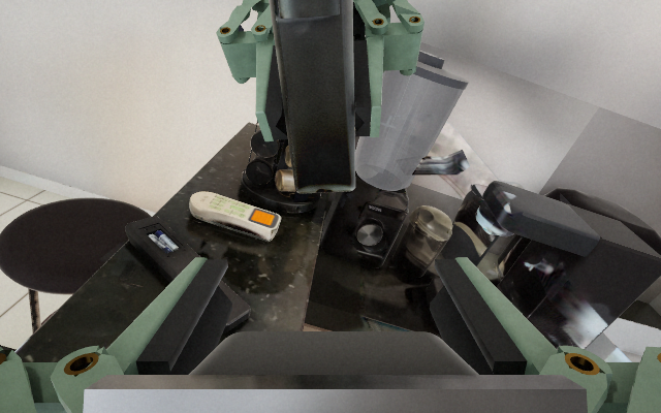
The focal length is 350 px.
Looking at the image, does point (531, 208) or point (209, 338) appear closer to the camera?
point (209, 338)

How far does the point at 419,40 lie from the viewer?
19.6 centimetres

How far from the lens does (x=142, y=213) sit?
115.2 centimetres

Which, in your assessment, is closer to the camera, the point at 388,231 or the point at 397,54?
the point at 397,54

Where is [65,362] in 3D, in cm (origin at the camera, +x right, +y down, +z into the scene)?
(-5.5, 3.2, 7.3)

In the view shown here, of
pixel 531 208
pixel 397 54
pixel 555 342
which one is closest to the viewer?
pixel 397 54

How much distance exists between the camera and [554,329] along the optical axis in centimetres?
71.2

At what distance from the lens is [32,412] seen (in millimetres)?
63

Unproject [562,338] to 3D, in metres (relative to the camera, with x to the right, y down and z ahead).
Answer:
(0.473, 0.269, 0.721)

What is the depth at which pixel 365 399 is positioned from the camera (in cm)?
1.9

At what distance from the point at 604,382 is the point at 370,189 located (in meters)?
0.715

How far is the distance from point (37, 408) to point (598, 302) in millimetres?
836

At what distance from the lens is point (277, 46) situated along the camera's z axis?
0.503 feet

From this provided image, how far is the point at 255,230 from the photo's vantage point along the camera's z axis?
555 millimetres

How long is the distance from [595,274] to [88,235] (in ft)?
4.004

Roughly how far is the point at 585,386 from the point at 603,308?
787 millimetres

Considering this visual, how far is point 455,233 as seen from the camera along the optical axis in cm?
96.2
